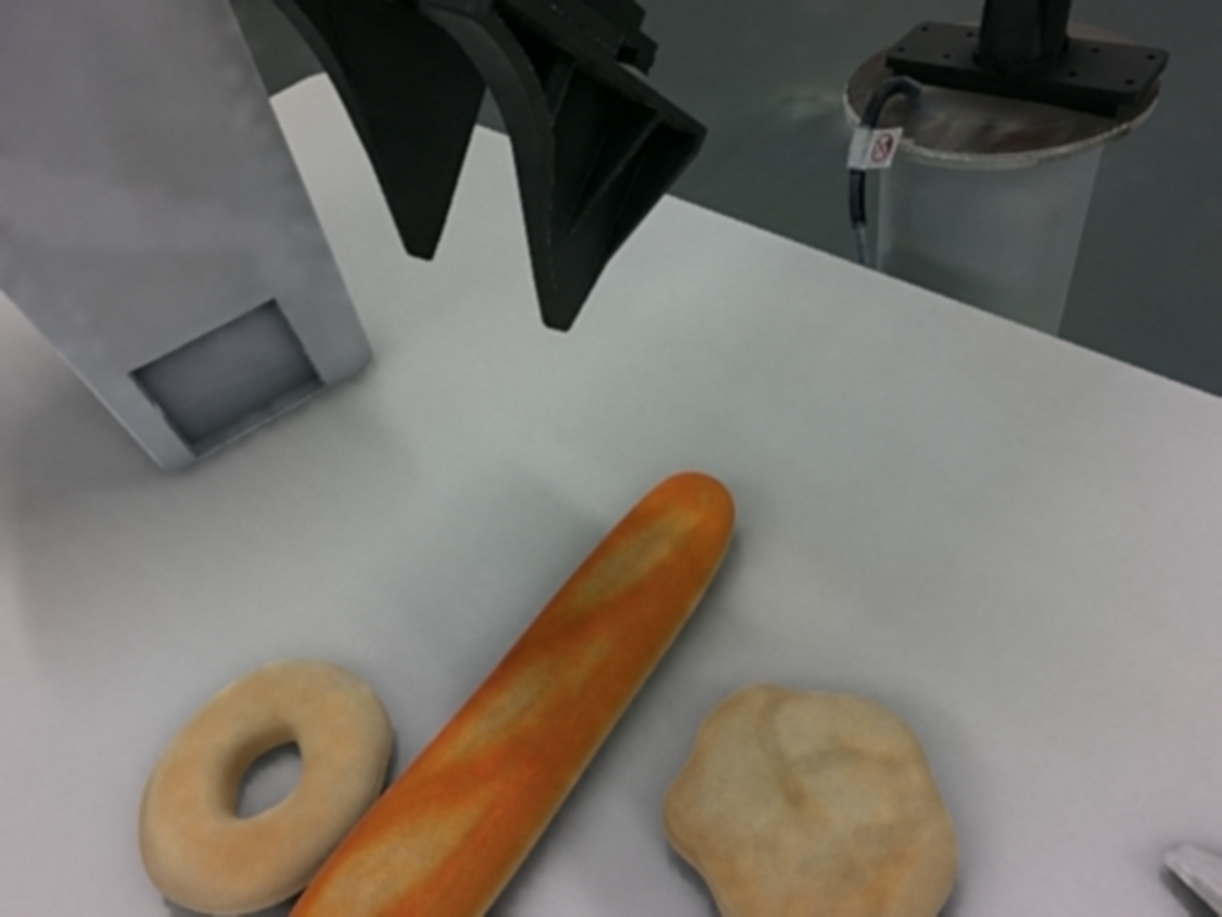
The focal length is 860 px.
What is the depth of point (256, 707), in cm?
38.6
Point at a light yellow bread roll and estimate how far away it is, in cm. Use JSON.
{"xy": [799, 799], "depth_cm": 30.0}
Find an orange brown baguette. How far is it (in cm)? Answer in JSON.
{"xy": [499, 776], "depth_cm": 33.1}
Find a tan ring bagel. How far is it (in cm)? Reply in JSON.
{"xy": [247, 868], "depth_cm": 33.8}
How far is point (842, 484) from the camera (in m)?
0.440
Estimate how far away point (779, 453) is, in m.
0.461
